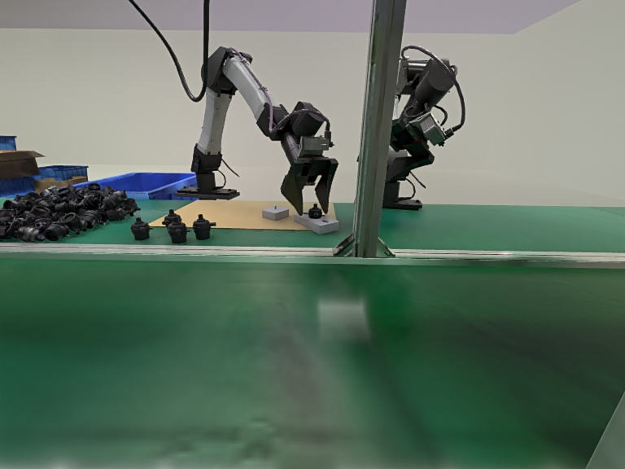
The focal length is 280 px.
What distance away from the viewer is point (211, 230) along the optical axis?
25.07 inches

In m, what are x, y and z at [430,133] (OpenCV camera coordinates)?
(0.223, -0.192, 0.532)

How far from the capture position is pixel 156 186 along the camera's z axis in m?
1.36

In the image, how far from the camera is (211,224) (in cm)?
58.5

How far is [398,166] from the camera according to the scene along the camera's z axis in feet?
2.18

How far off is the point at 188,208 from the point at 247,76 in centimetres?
38.9

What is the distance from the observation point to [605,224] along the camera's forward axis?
28.54 inches

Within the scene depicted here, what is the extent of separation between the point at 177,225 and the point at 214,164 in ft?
1.49

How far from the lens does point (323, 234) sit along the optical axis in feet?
2.05

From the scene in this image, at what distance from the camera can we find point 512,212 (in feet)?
2.69

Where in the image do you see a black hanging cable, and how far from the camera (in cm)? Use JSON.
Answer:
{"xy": [151, 24], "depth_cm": 43.8}

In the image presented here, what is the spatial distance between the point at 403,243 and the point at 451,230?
0.16 m

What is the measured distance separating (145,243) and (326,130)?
0.44 metres

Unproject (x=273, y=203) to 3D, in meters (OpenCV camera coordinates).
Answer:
(-0.121, -0.098, 0.882)

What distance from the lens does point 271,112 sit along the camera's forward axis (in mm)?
674

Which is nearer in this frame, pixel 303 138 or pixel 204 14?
pixel 204 14

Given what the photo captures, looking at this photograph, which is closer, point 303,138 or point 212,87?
point 303,138

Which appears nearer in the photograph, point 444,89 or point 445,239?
point 444,89
